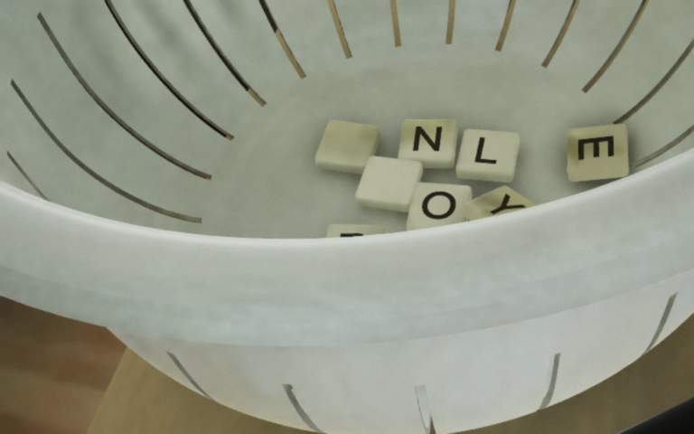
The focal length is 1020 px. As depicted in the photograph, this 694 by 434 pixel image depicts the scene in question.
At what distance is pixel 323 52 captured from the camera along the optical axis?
376 millimetres

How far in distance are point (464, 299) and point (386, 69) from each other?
0.238 metres

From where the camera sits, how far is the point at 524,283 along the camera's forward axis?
145mm

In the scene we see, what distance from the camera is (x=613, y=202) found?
0.489 ft

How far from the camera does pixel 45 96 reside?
30.3 cm

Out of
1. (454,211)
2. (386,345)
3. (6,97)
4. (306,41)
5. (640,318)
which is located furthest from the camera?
(306,41)

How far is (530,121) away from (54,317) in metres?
1.075

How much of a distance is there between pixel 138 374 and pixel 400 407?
14.0 centimetres

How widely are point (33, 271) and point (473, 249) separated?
0.223ft

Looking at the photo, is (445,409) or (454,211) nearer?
(445,409)

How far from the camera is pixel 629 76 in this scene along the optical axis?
13.39 inches

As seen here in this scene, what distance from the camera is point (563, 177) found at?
1.091 feet

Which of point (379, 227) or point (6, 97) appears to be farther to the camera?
point (379, 227)

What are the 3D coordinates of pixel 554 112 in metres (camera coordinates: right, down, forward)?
(0.071, -0.036, 0.350)

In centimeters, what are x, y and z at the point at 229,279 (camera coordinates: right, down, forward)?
(-1.7, 0.9, 15.0)

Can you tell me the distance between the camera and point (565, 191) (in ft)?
1.079

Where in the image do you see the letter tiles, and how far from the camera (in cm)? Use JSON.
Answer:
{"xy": [601, 149], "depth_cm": 32.6}

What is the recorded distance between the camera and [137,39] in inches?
13.49
